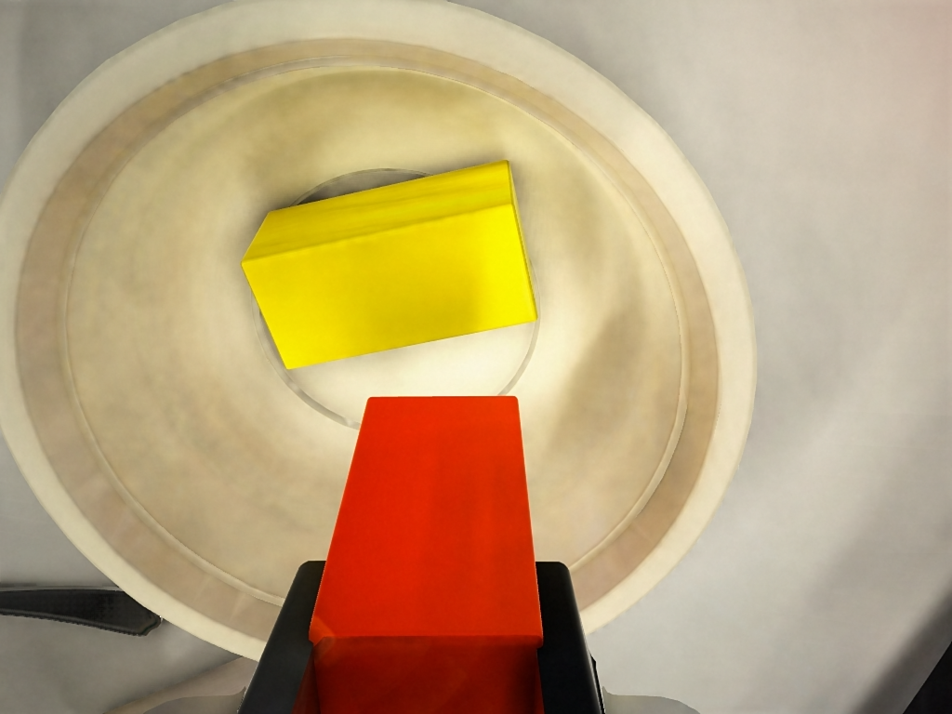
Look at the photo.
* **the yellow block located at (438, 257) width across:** 4 cm
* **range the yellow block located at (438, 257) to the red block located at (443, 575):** 8 cm
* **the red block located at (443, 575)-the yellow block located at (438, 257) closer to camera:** the red block
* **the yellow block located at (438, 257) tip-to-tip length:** 6 cm
